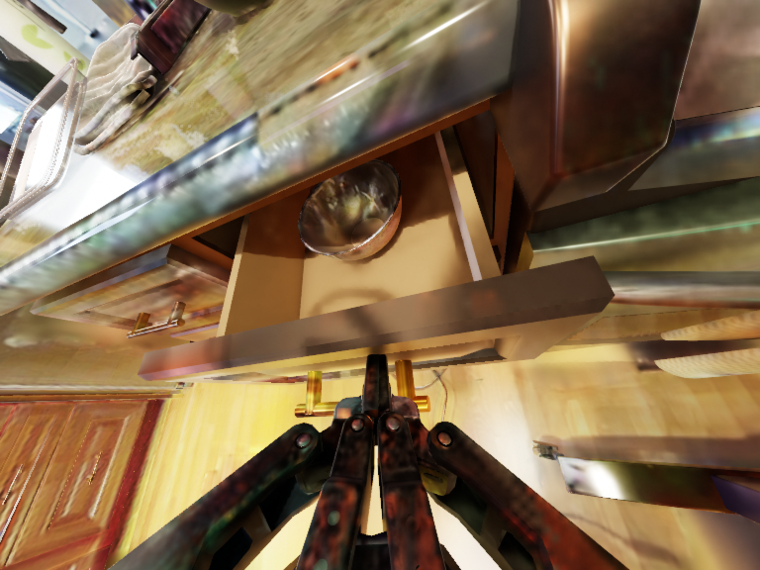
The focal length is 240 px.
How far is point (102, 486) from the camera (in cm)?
103.2
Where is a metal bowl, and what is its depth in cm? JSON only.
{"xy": [348, 232], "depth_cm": 31.3}
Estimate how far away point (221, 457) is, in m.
1.11
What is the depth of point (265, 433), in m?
1.07
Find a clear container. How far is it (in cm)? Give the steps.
Location: (43, 158)
Edge pixels: (21, 212), (71, 57)
Apparent span = sqrt((71 - 21)**2 + (212 - 57)**2) = 163 px
Actual span ~ 17.3 cm
Depth = focal length * actual span / apparent span = 240 * 17.3 / 163 = 25.5 cm
